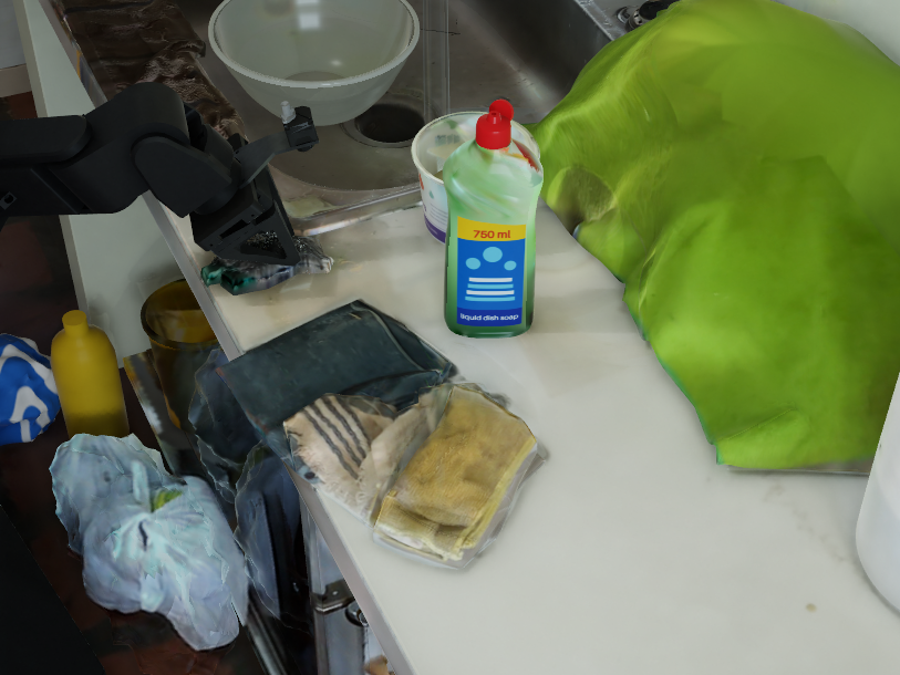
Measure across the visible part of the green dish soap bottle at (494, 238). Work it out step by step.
Real size ≈ 7.5 cm
Opposite edges: (445, 238), (535, 238)
Size in the image = 535 − 445 = 90 px
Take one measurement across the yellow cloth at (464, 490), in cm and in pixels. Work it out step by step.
Real size ≈ 8.3 cm
Opposite edges: (411, 457), (504, 514)
Size in the image = √((504 − 411)² + (514 − 457)²) = 109 px
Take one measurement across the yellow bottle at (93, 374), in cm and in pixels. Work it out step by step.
Real size ≈ 9.6 cm
Opposite edges: (55, 381), (118, 370)
Size in the image = √((118 − 55)² + (381 − 370)²) = 64 px
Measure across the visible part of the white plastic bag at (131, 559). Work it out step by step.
Real size ≈ 20.5 cm
Opposite edges: (83, 581), (214, 524)
Size in the image = √((214 − 83)² + (581 − 524)²) = 143 px
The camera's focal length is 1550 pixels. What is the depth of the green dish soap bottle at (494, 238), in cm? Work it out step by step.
Depth = focal length × real size / size in the image = 1550 × 7.5 / 90 = 129.2 cm
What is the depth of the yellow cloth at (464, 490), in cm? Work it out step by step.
Depth = focal length × real size / size in the image = 1550 × 8.3 / 109 = 118.0 cm
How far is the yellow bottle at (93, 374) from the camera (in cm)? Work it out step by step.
Depth = focal length × real size / size in the image = 1550 × 9.6 / 64 = 232.5 cm
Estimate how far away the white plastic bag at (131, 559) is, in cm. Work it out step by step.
Depth = focal length × real size / size in the image = 1550 × 20.5 / 143 = 222.2 cm
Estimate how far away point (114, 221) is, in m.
2.462
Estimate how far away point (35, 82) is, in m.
2.292
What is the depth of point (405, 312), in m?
1.360
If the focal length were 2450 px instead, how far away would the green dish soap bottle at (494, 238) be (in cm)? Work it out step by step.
Depth = focal length × real size / size in the image = 2450 × 7.5 / 90 = 204.2 cm
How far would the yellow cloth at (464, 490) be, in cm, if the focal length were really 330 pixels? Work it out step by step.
Depth = focal length × real size / size in the image = 330 × 8.3 / 109 = 25.1 cm
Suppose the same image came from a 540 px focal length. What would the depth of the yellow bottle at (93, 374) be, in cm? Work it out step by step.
Depth = focal length × real size / size in the image = 540 × 9.6 / 64 = 81.0 cm
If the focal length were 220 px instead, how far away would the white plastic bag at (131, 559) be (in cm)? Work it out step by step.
Depth = focal length × real size / size in the image = 220 × 20.5 / 143 = 31.5 cm
